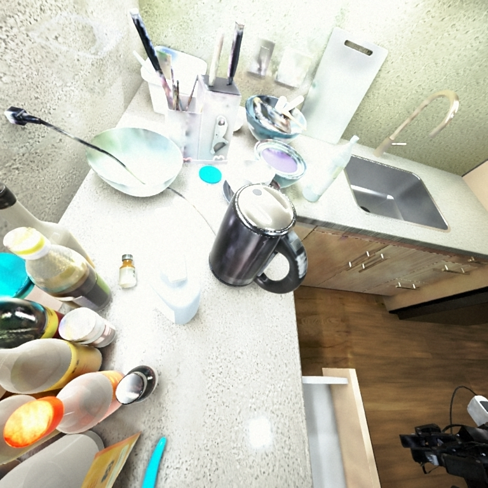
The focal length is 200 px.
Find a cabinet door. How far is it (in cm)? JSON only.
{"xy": [379, 274], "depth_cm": 128.1}
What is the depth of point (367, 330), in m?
1.551
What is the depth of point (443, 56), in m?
0.820
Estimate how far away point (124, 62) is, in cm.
68.2
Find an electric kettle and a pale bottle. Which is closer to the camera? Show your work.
Electric kettle: at (240, 236), depth: about 36.3 cm
Pale bottle: at (312, 188), depth: about 73.9 cm
Compare the depths: 36.3 < 73.9
Answer: electric kettle
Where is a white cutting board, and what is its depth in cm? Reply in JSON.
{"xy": [324, 102], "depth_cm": 92.1}
